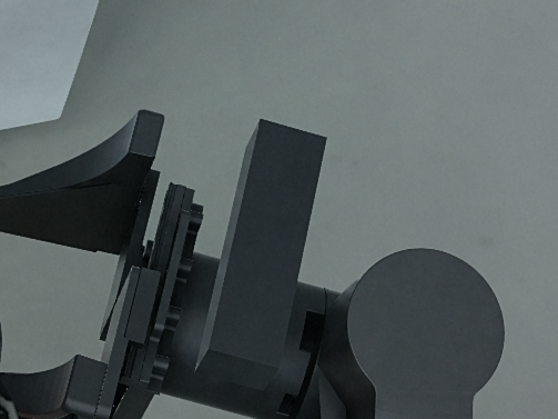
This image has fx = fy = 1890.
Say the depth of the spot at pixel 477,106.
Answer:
116.6 cm
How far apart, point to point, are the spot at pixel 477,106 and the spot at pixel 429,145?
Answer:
4.2 cm
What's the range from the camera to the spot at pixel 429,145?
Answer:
115.1 cm
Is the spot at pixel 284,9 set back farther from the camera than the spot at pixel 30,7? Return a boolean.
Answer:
True
